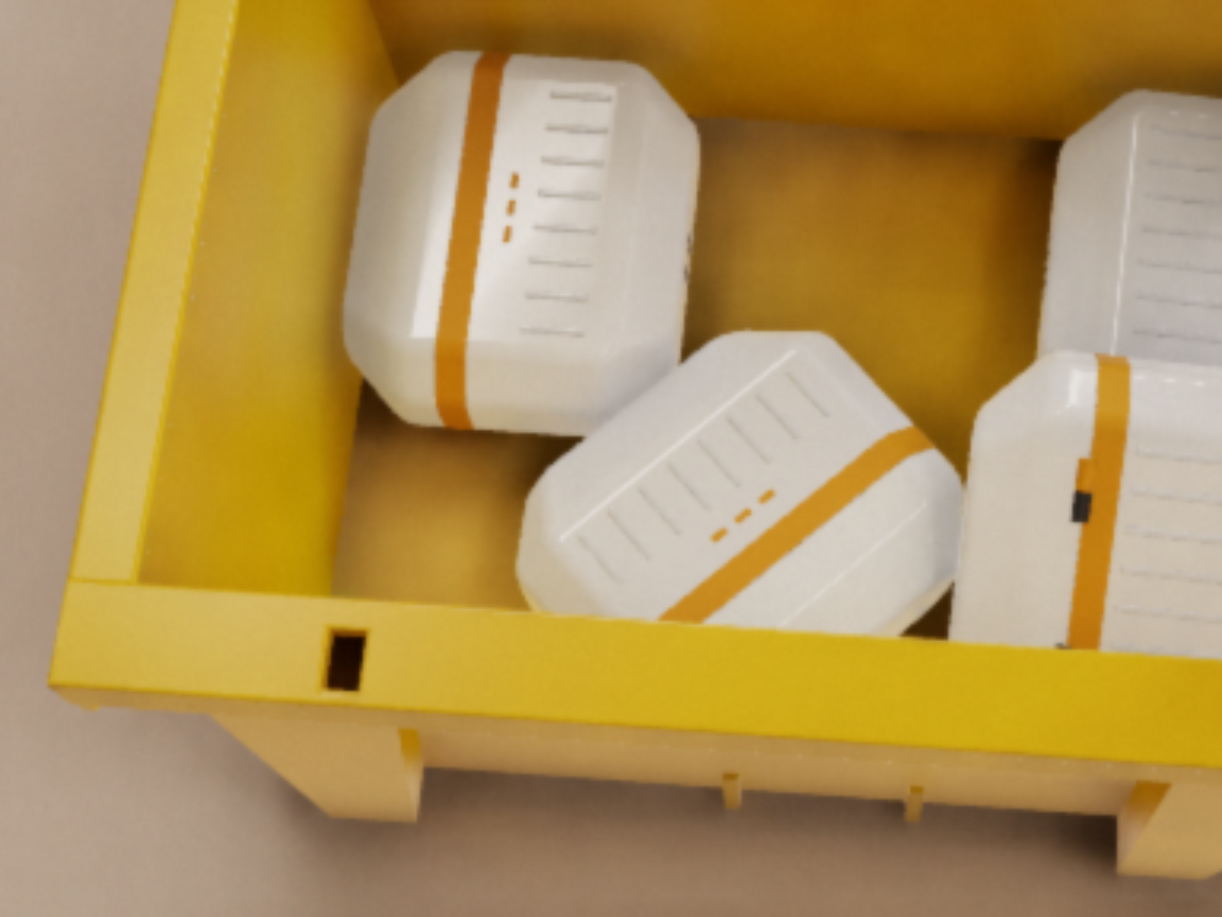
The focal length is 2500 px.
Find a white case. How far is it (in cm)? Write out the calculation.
Location: (510, 297)
Opposite edges: (504, 429), (537, 57)
Size in pixels = √((537 − 504)² + (429 − 57)²) = 373 px
Physical size ≈ 5.0 cm
Depth = focal length × physical size / size in pixels = 2500 × 5.0 / 373 = 33.5 cm
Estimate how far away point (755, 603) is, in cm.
30.2
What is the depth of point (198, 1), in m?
0.271
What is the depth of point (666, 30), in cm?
32.8
